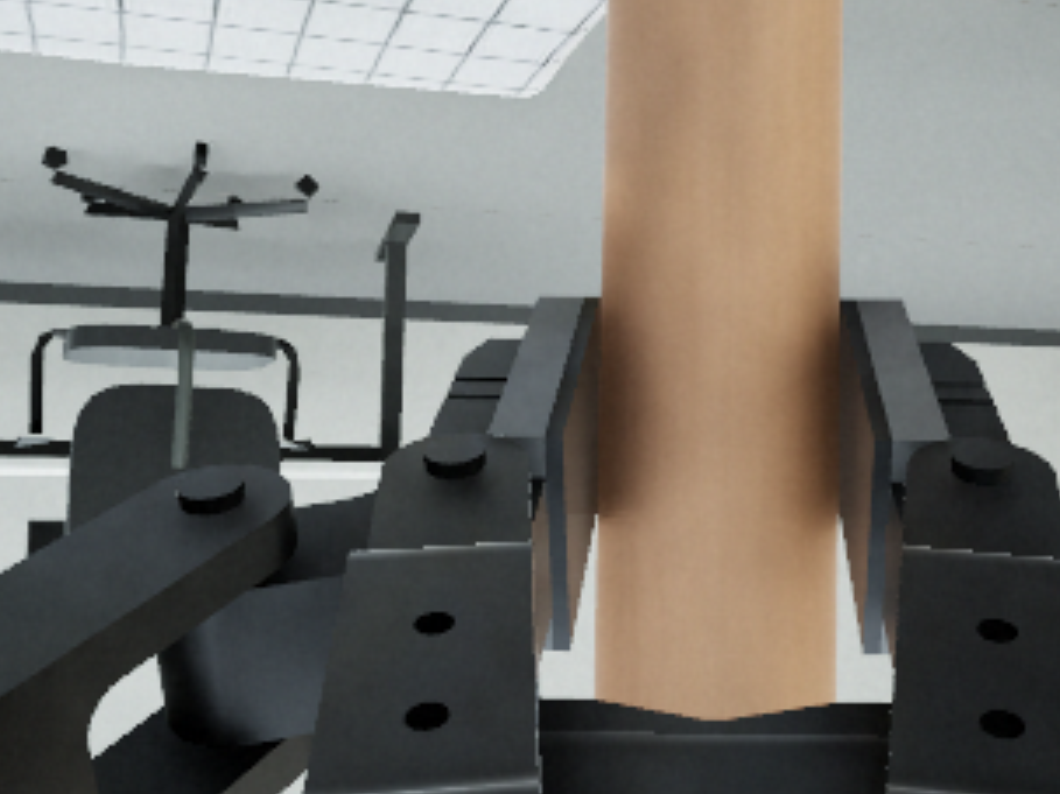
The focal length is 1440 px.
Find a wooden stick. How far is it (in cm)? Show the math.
Position in the image: (683, 267)
Opposite edges: (602, 197), (842, 200)
Span in pixels = sqrt((842 - 602)^2 + (200 - 197)^2) = 240 px
Actual span ≈ 2.6 cm
Distance from the camera = focal length * actual span / span in pixels = 1440 * 2.6 / 240 = 15.6 cm
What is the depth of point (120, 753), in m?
0.113
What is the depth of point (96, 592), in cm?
10.0
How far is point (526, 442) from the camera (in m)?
0.124
